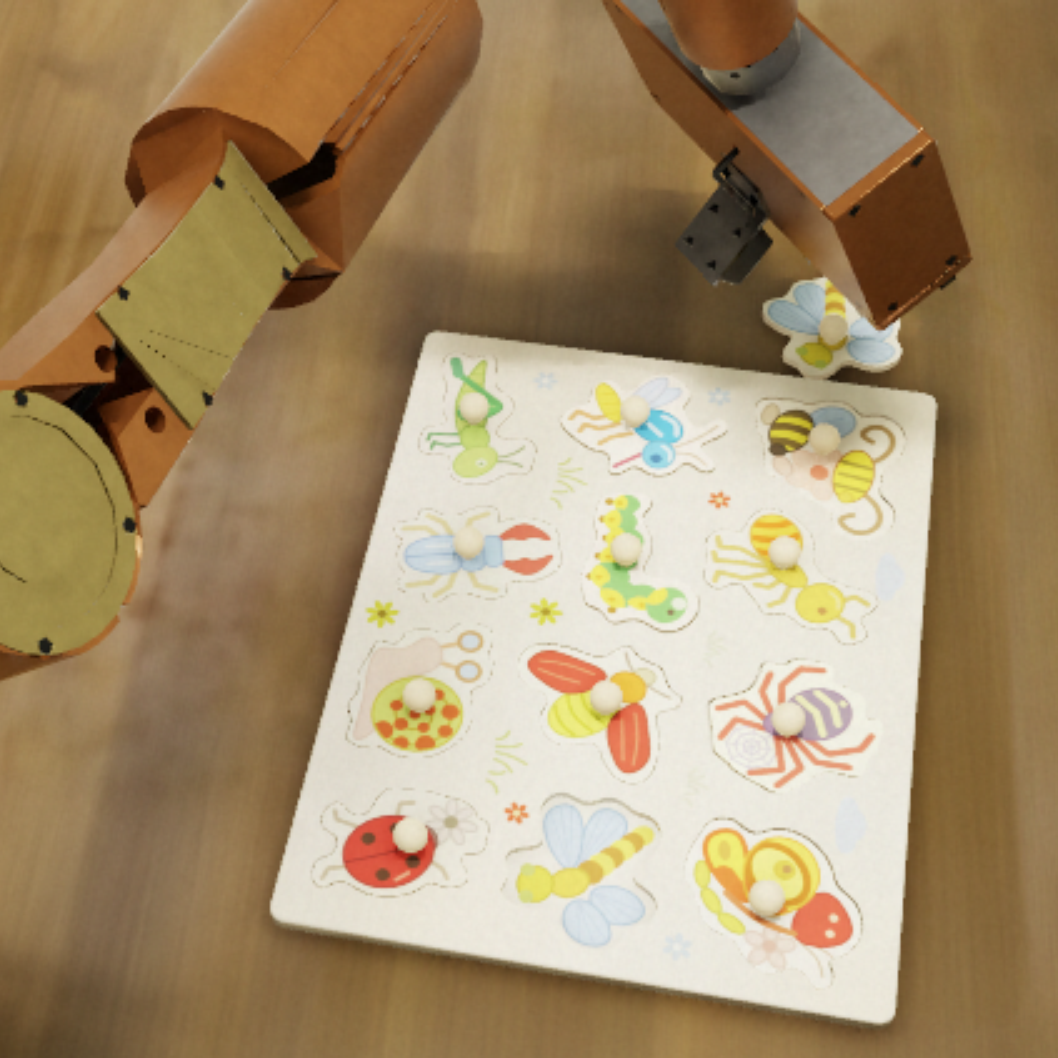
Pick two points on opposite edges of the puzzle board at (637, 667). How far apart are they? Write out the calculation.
Real span ≈ 22.3 cm
Edges: (348, 619), (915, 714)
Span in the image = sqrt((915 - 348)^2 + (714 - 619)^2) = 575 px
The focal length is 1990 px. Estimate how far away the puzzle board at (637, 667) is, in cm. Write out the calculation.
Depth = focal length * real span / span in the image = 1990 * 22.3 / 575 = 77.2 cm
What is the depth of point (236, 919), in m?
0.72
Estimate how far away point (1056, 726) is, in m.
0.76
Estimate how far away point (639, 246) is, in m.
0.92
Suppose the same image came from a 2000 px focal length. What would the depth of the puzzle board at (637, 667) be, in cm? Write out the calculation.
Depth = focal length * real span / span in the image = 2000 * 22.3 / 575 = 77.6 cm
